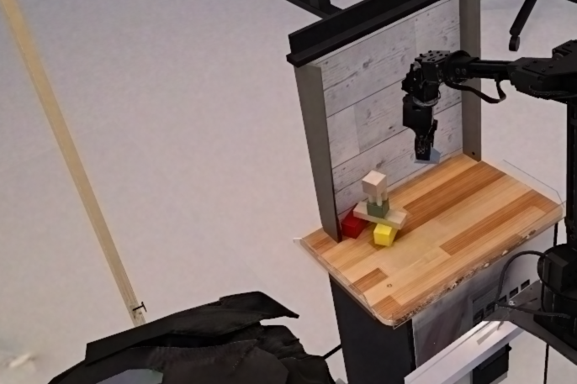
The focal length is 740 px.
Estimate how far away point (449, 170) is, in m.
1.417
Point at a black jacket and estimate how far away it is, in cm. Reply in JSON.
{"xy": [222, 366], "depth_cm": 113.7}
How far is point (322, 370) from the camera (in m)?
1.117
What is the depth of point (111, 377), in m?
1.185
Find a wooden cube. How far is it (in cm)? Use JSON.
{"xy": [371, 185], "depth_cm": 123.5}
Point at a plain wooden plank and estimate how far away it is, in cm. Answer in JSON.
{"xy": [361, 211], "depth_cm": 130.3}
